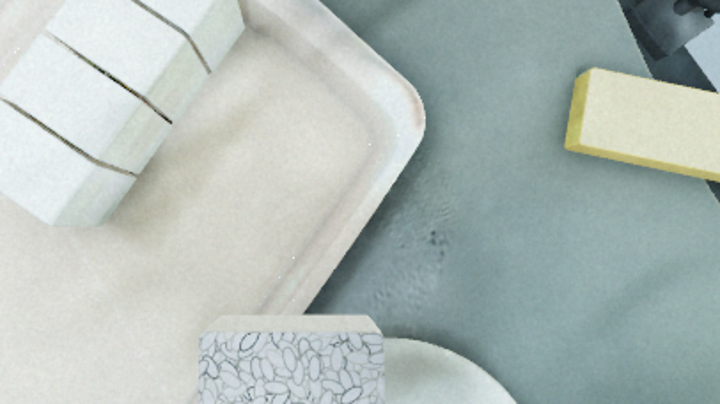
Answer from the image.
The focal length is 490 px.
**In three-dimensional space, how far apart are point (637, 213) and point (403, 305) (centimetres)? Round it.**
9cm

**How much distance lies between the yellow block near (676, 132) and point (48, 266), point to point (centimetres)? Round it.**
23cm

**Report the depth value at the yellow block near (676, 132). I need it in centimetres. Round it.**
18cm

**How far is point (98, 206) located from point (121, 348) (centimetres)? Round it.**
5cm

**What is the distance between point (355, 211) and point (112, 289), measured point to point (centimetres)? Round it.**
9cm

**i need the depth for point (121, 348)
I need it in centimetres. Round it.**
16cm

**Which is further off, point (403, 305) or point (98, 206)?**
point (403, 305)

**distance camera point (48, 266)
I need it in centimetres. Round it.**
16cm

